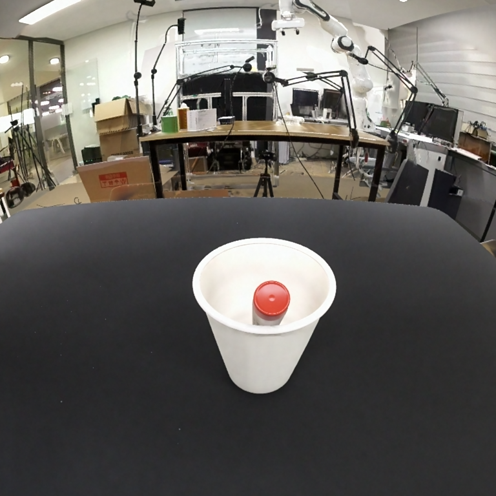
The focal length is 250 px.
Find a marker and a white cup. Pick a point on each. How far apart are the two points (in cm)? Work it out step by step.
Marker: at (267, 293), depth: about 10.7 cm
White cup: at (235, 269), depth: about 19.4 cm
Offset in the image plane: about 1.8 cm
Depth offset = 19.4 - 10.7 = 8.7 cm
Distance = sqrt(offset in the image plane^2 + depth offset^2) = sqrt(1.8^2 + 8.7^2) = 8.9 cm
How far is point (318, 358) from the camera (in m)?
0.217
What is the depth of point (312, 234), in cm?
41.4
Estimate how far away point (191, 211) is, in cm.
49.6
